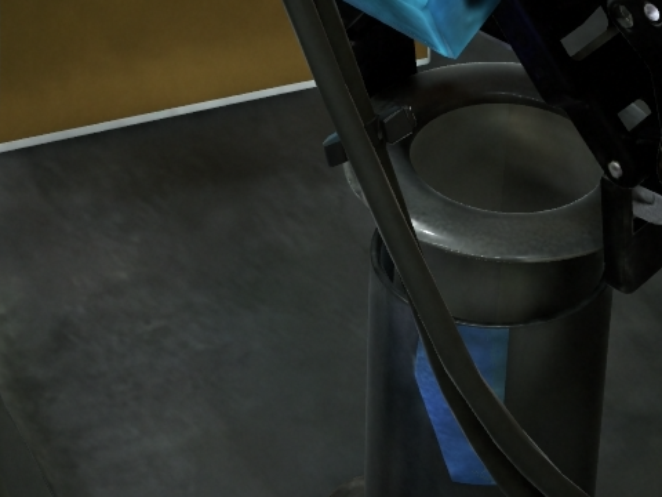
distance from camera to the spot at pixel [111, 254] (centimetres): 108.6
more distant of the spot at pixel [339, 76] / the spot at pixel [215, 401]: spot at pixel [215, 401]
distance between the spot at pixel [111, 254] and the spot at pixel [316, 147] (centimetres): 9.0
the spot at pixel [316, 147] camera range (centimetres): 113.6
